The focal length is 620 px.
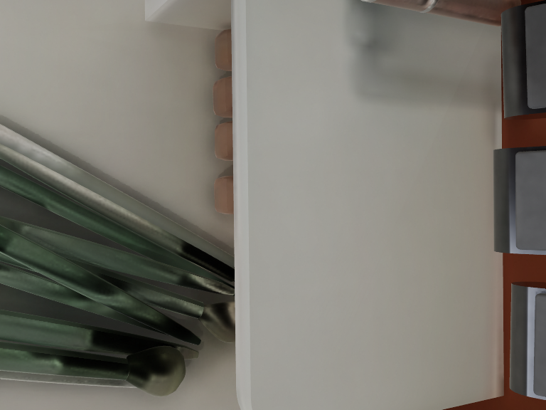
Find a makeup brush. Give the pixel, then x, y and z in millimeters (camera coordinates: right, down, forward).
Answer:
(30, 149), at (-102, -23, 260)

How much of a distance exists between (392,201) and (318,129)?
4.1 cm

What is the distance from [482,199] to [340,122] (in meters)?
0.074

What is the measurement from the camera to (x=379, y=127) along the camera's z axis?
0.226 m

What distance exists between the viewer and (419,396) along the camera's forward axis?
235 millimetres

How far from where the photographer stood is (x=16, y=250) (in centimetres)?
24.6

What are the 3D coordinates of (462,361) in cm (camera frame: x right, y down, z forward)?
(7.5, 6.2, 24.5)

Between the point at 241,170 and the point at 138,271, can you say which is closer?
the point at 241,170

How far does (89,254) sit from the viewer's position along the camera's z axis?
0.868 feet

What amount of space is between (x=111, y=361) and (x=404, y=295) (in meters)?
0.130

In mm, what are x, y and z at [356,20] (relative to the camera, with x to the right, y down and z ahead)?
(30, -65, 221)

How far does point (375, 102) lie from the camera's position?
0.225 metres

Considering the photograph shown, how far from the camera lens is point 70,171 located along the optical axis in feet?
0.878

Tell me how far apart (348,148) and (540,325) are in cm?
9.0

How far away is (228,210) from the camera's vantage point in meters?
0.292

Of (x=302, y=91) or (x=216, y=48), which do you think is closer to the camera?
(x=302, y=91)

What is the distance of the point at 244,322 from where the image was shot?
0.673ft
